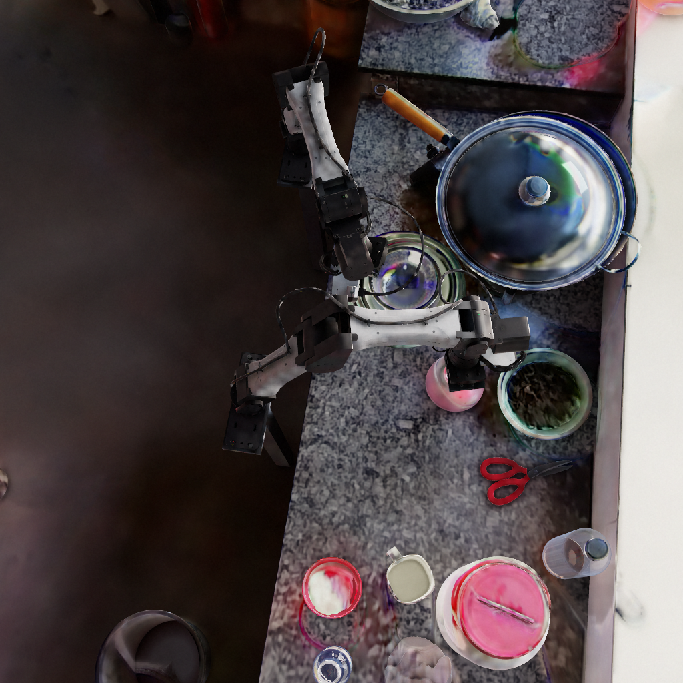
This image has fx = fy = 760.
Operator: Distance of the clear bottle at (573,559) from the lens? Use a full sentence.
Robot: From the viewpoint of this photo, the clear bottle at (573,559) is 1.28m away.
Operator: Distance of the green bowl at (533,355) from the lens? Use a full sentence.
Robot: From the viewpoint of this photo, the green bowl at (533,355) is 1.56m away.
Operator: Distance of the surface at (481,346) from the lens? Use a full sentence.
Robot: From the viewpoint of this photo, the surface at (481,346) is 1.25m away.
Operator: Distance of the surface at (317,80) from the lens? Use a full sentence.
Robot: From the viewpoint of this photo, the surface at (317,80) is 1.31m away.
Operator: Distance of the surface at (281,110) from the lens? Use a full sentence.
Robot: From the viewpoint of this photo, the surface at (281,110) is 1.63m away.
